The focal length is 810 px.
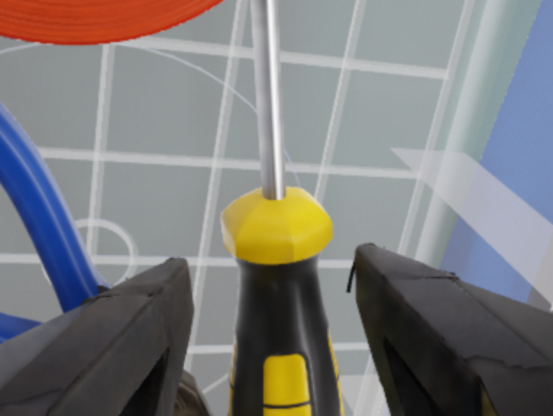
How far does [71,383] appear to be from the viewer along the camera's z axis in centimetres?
9.8

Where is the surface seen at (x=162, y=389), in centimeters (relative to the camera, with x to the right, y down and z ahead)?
(-1.9, 3.1, 14.1)

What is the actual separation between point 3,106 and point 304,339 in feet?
0.241

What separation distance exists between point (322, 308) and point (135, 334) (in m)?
0.056

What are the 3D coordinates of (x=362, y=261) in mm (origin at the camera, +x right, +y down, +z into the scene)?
(16, 10, 153)

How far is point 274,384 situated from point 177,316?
3.0 centimetres

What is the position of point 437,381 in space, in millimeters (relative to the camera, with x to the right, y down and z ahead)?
(21, 23, 107)

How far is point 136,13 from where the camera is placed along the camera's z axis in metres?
0.115

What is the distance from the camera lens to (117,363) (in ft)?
0.377

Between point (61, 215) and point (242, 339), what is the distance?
0.148ft

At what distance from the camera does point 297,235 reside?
155mm

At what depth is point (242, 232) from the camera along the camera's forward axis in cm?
15.7

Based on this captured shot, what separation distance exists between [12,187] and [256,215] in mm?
45

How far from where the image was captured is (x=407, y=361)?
0.125 m

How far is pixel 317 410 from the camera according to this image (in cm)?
17.2

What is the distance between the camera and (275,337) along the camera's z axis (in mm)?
166

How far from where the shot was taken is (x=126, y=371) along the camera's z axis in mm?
119

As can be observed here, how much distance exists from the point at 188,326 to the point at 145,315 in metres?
0.032
